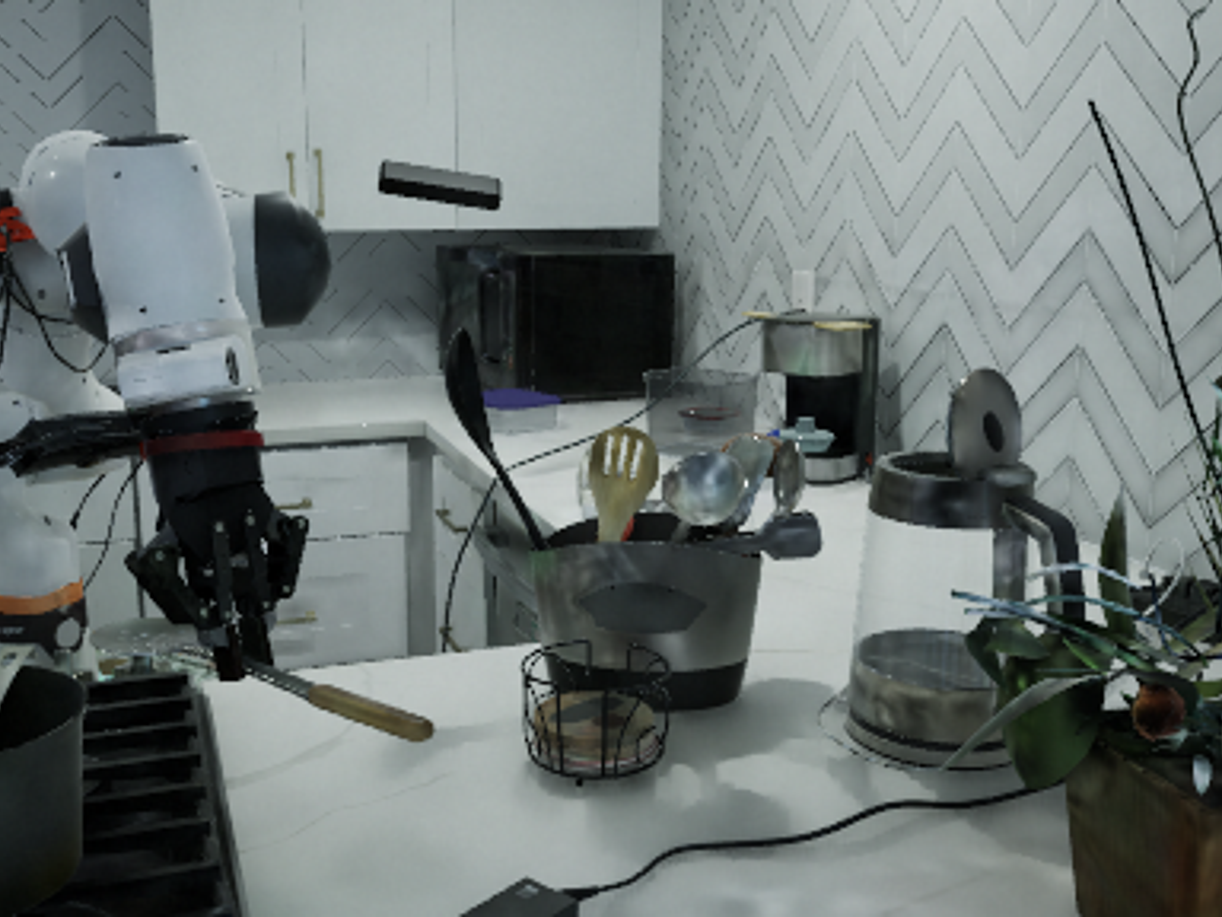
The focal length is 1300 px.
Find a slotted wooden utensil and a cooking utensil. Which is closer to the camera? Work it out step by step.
Slotted wooden utensil: at (622, 491), depth ≈ 110.2 cm
Cooking utensil: at (342, 705), depth ≈ 80.0 cm
Depths: 80.0 < 110.2
Closer to the camera: cooking utensil
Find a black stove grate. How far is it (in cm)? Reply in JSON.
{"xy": [144, 886], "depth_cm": 83.3}
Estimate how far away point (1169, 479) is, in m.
1.575
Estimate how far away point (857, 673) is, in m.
1.107
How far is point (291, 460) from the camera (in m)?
2.604
